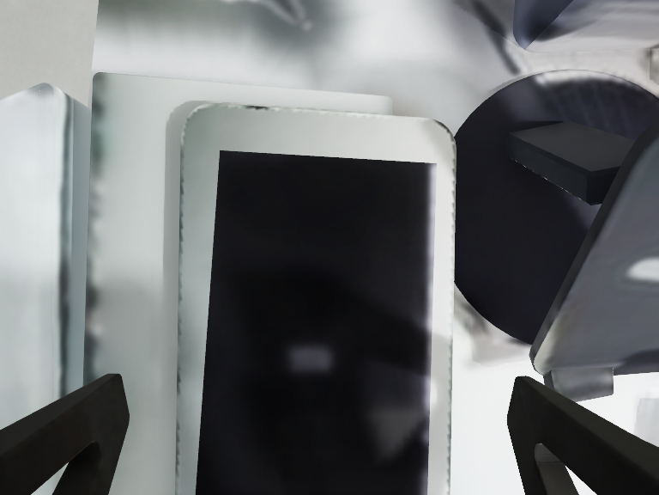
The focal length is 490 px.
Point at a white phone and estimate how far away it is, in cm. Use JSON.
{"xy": [269, 335], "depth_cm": 12.2}
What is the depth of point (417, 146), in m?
0.124
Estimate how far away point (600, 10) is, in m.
0.137
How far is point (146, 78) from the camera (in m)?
0.132
